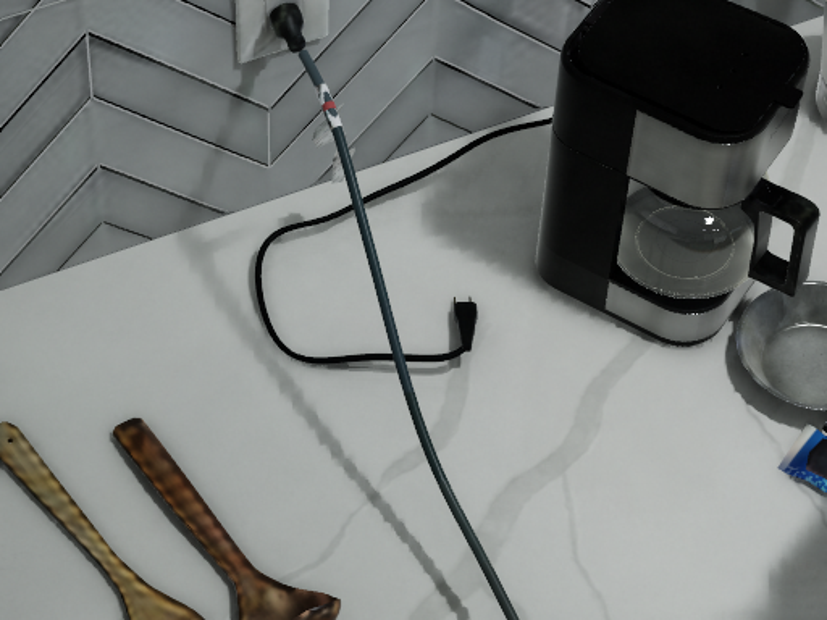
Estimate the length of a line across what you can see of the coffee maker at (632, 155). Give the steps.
Actual span: about 16.5 cm
Endpoints: (551, 134), (755, 187)
Apparent span = sqrt((755 - 551)^2 + (187 - 134)^2) = 211 px
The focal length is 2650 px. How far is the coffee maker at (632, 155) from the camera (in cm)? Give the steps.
Distance = focal length * actual span / apparent span = 2650 * 16.5 / 211 = 207.2 cm
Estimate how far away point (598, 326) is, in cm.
216.0
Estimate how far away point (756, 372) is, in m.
2.115
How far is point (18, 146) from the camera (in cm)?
204.9
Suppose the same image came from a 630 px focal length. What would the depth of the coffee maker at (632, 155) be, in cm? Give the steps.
Distance = focal length * actual span / apparent span = 630 * 16.5 / 211 = 49.3 cm
